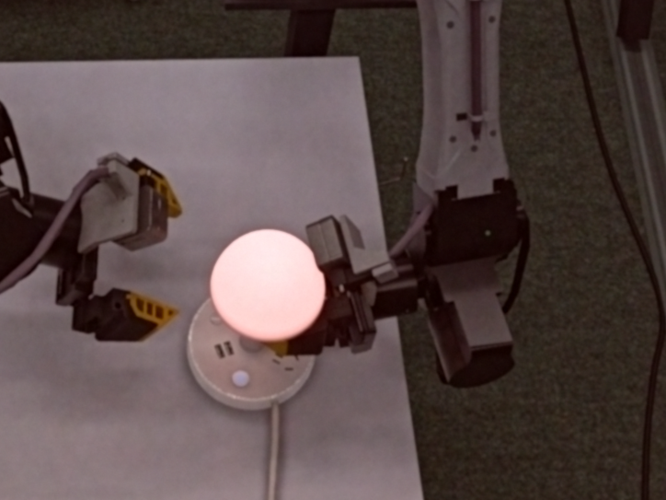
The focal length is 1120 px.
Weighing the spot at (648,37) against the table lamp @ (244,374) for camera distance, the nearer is the table lamp @ (244,374).
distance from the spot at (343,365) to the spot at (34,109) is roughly 0.4 metres
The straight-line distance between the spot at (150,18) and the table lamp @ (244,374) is 1.1 metres.
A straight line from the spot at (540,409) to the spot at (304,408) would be 0.8 metres long.
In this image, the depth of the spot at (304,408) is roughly 1.0 metres.
